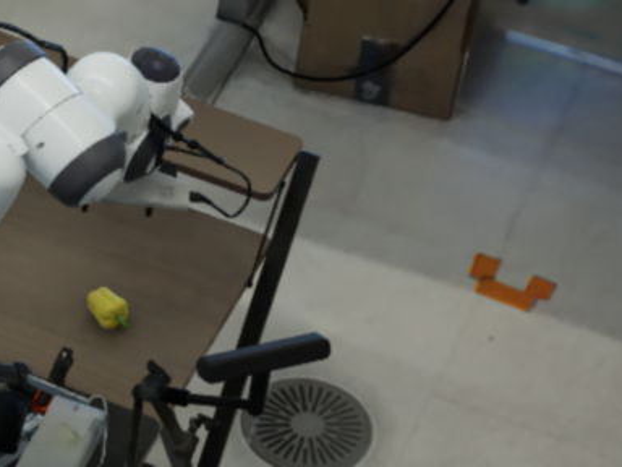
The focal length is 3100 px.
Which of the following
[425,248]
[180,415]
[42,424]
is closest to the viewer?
[42,424]

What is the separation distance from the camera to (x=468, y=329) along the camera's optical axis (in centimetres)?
563.8

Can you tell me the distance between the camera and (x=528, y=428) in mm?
5480

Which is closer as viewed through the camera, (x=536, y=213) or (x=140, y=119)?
(x=140, y=119)

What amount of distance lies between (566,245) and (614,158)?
0.280m

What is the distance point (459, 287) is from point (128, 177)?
5.516 ft

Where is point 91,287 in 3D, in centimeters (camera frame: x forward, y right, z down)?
(459.1, -32.5, 8.0)

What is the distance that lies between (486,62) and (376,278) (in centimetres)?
67.8

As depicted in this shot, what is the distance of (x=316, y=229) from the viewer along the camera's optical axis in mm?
5779

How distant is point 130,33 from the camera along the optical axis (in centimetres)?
611.6

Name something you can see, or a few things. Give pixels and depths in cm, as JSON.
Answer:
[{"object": "yellow bell pepper", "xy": [109, 304], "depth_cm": 450.9}]

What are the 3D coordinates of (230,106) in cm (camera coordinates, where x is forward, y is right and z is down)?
(599.7, -15.5, -24.6)

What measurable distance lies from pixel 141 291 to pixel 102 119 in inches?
34.67

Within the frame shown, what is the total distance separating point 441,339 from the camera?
561.2cm

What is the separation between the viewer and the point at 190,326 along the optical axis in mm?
4557

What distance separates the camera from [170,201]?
13.898 ft

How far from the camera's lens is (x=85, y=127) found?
371.3 cm

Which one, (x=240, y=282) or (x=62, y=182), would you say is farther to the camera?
(x=240, y=282)
